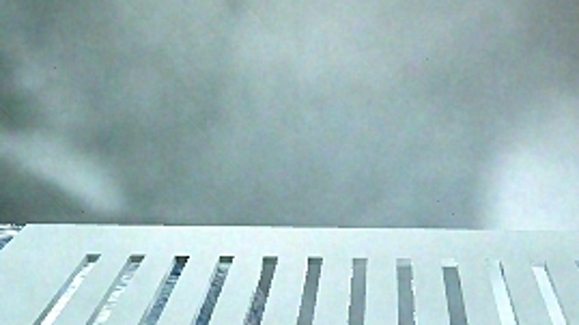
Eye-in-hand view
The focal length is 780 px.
Looking through the camera, the spot at (472, 315) is about 6.8 centimeters away.
Looking through the camera, the spot at (171, 257) is about 8.1 centimeters away.
As far as I can tell, the spot at (339, 315) is 6.9 centimeters from the camera.
The range from the camera to the spot at (171, 252) is 8.2 centimeters.
Relative to the camera, the spot at (560, 291) sits at a depth of 7.1 centimeters.
